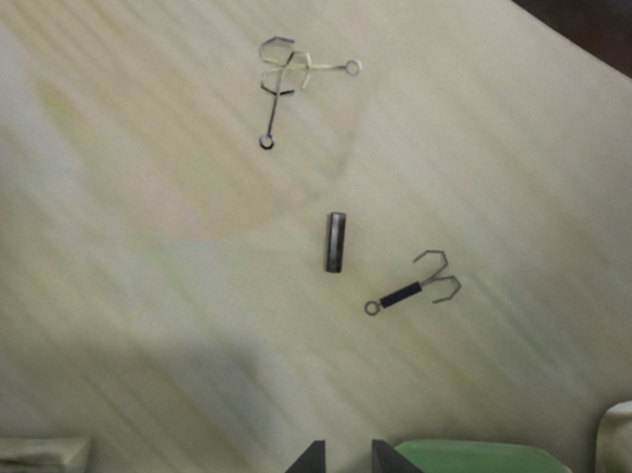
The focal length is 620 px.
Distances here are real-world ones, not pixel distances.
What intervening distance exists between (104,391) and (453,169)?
12.0cm

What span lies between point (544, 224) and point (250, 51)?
95mm

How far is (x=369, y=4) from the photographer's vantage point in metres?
0.170

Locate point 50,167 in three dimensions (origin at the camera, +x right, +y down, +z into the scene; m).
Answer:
(-0.075, -0.020, 0.177)

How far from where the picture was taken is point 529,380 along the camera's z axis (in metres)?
0.180

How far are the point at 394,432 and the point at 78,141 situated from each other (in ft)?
0.404

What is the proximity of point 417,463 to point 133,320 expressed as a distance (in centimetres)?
8.9

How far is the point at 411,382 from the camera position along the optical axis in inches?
7.14

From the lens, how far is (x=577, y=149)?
173 millimetres

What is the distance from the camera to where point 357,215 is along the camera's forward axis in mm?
176

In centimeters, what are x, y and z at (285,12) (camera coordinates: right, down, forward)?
(-0.8, -6.2, 17.1)

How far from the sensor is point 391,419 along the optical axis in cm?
18.3

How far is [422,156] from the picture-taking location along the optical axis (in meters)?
0.174

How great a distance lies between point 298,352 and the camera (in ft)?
0.594

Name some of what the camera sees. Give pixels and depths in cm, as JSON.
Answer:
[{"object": "dark hexagonal tube", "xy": [338, 227], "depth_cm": 17.1}, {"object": "small hook", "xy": [387, 300], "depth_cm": 17.5}]
